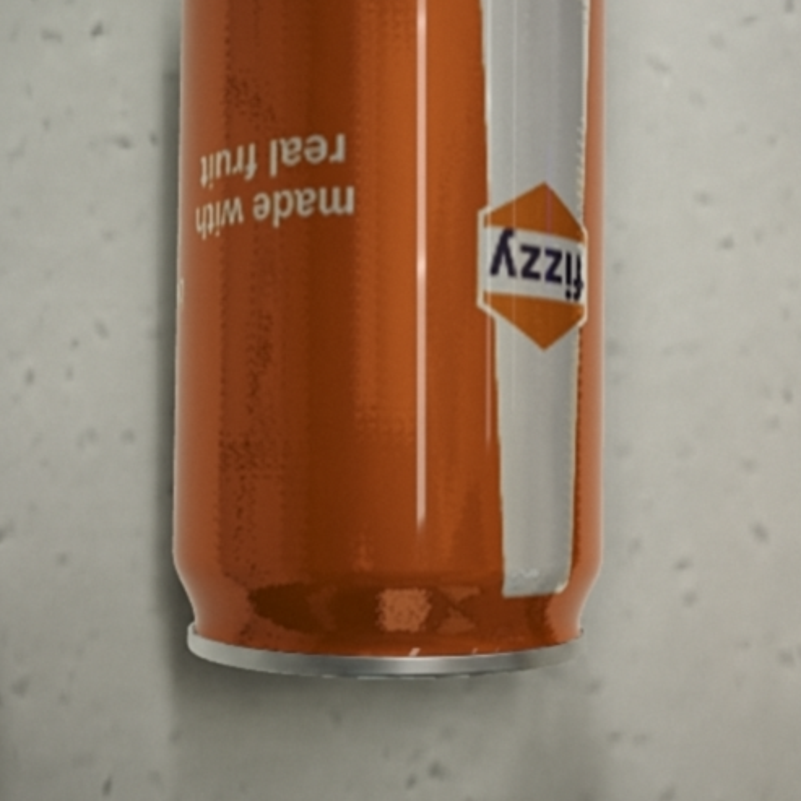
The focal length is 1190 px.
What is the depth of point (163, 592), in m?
0.19
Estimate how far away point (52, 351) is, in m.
0.19
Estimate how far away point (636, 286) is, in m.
0.19
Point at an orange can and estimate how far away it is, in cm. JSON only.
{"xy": [317, 108], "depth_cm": 13.6}
